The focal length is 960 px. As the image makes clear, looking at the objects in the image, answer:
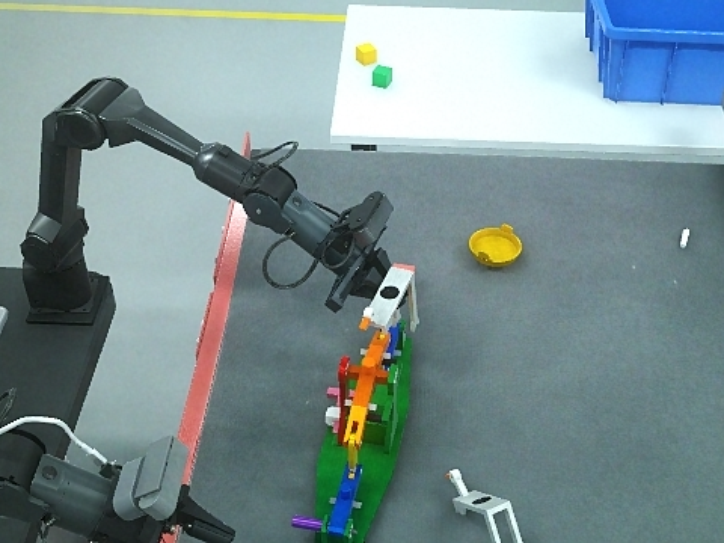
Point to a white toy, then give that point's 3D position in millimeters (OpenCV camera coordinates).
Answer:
(382, 314), at (26, 55, 1226)

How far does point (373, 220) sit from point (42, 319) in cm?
61.9

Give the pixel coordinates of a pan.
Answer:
(498, 246)

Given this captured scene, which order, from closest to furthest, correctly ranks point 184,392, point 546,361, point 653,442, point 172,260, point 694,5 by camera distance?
point 653,442 < point 546,361 < point 694,5 < point 184,392 < point 172,260

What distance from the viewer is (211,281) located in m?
2.73

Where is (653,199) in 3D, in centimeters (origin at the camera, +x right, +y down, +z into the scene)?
(53.1, -13.0, 173.0)

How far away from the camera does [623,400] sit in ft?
4.51

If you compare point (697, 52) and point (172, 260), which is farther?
point (172, 260)

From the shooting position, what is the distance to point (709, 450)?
4.290 ft

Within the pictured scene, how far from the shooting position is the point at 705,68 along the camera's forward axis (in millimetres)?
2019

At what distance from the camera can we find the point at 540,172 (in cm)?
179.0

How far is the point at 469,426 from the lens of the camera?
52.89 inches

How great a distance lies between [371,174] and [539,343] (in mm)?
503

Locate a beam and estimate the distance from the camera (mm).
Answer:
(367,374), 1226 mm

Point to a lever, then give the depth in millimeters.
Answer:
(349, 501), 1189 millimeters

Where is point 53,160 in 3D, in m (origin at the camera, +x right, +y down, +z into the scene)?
(-0.429, -0.154, 1.349)

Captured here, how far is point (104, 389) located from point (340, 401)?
4.312ft

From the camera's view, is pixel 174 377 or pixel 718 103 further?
pixel 174 377

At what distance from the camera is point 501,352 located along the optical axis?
1450 mm

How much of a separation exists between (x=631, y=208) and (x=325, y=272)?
22.46 inches

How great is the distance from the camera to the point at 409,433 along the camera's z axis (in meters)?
1.33
